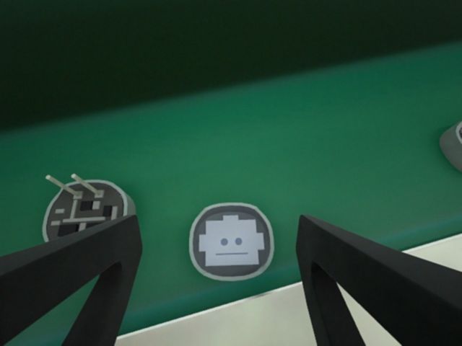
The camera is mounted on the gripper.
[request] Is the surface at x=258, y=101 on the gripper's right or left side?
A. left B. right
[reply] B
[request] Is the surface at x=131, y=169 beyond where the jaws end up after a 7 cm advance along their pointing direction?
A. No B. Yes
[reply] A
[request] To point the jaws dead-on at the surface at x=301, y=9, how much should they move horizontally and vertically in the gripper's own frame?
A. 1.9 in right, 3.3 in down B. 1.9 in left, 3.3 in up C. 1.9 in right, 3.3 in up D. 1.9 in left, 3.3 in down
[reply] C
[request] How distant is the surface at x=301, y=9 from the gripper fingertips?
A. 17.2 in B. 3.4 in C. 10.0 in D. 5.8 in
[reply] D
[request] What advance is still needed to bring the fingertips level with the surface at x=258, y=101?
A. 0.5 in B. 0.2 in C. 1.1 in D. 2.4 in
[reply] D
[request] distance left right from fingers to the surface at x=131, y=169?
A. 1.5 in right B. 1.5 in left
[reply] B
